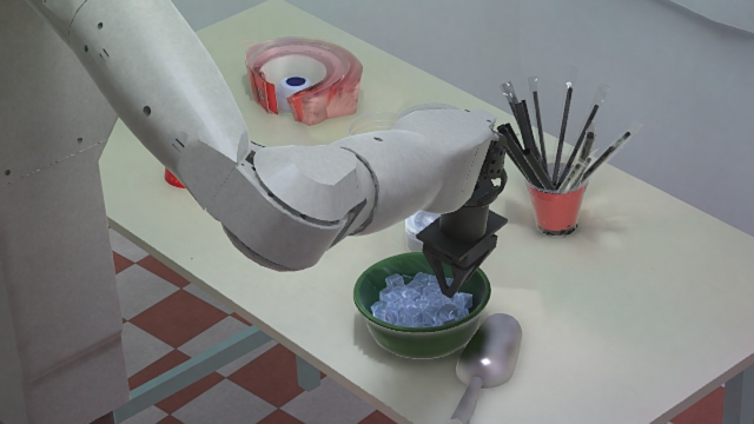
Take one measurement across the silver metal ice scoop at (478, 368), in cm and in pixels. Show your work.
Real span ≈ 7.0 cm
Endpoints: (457, 361), (509, 379)
Apparent span = √((509 − 457)² + (379 − 361)²) = 55 px
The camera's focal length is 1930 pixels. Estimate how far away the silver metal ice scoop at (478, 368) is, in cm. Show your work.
Distance = focal length × real span / apparent span = 1930 × 7.0 / 55 = 245.6 cm
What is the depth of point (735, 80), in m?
3.692
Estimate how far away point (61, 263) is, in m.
2.439
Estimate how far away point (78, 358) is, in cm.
253.4
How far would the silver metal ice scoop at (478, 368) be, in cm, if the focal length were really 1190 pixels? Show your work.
Distance = focal length × real span / apparent span = 1190 × 7.0 / 55 = 151.5 cm
